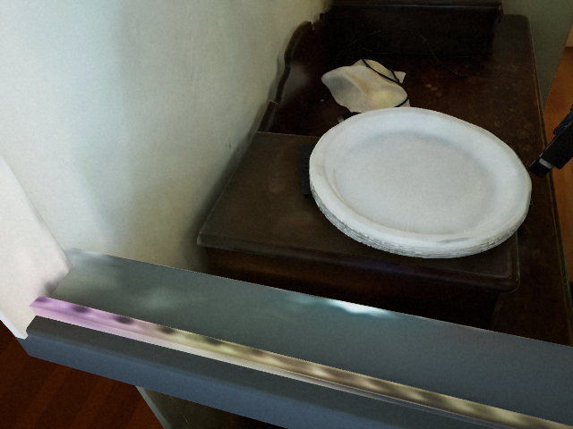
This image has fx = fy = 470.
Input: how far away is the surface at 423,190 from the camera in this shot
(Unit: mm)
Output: 579
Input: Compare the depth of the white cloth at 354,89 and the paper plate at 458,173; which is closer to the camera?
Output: paper plate
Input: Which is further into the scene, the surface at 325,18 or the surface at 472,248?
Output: surface at 325,18
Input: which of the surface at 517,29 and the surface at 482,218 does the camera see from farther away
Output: surface at 517,29
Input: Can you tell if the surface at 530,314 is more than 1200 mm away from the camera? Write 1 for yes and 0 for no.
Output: 0
